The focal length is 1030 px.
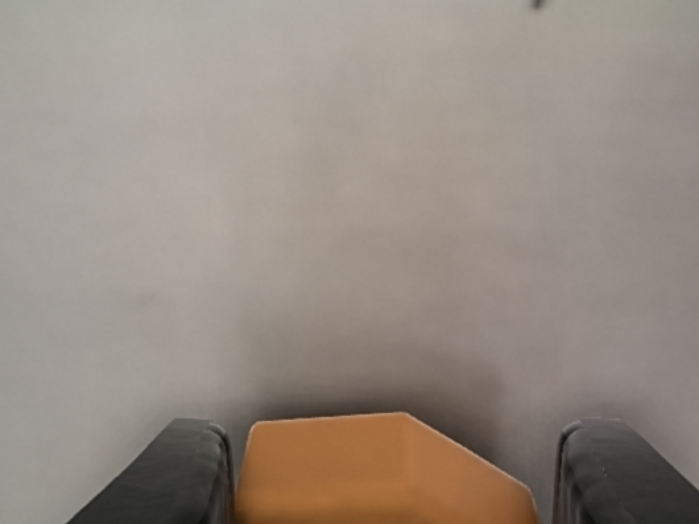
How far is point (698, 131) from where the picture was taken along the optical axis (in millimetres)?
83

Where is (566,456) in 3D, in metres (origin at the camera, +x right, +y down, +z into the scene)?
(0.016, 0.015, 0.077)

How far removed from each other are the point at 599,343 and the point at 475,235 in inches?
0.62

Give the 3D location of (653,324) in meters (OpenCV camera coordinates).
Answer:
(0.027, 0.006, 0.091)

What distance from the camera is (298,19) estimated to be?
80mm

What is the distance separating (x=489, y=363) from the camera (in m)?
0.093

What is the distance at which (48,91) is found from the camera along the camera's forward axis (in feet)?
0.273

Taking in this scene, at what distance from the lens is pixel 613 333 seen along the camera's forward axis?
0.092 m

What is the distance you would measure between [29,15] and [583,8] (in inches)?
1.70

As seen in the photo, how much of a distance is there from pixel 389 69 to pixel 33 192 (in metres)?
0.032

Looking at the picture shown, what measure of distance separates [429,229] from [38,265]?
34 mm

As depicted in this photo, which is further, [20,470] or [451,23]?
[20,470]

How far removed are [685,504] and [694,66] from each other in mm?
35

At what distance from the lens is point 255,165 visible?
0.280 feet

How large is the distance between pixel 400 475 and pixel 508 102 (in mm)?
31

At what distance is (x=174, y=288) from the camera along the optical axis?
0.298ft

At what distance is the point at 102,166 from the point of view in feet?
0.282

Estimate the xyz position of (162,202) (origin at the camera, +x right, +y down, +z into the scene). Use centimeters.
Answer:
(-1.6, -0.5, 8.7)

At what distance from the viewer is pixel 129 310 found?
9.2 cm
